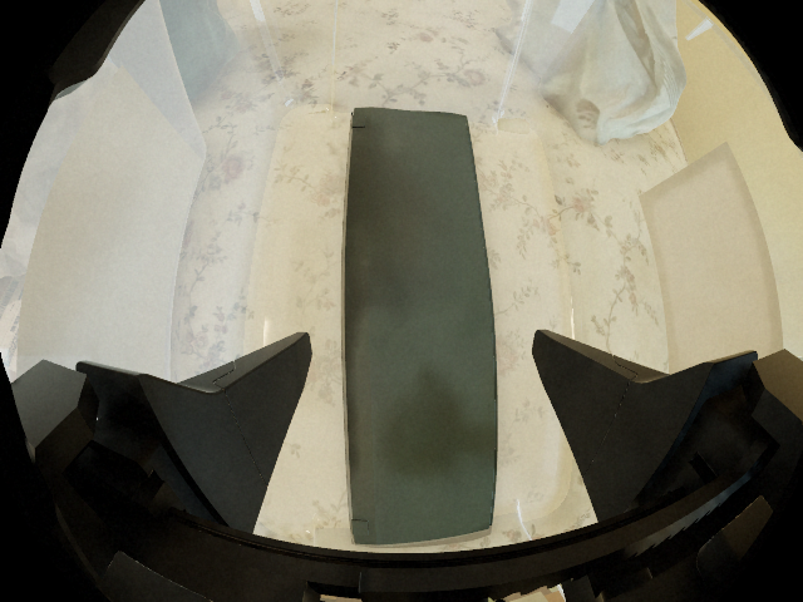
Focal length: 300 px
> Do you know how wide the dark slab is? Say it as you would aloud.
thirteen centimetres
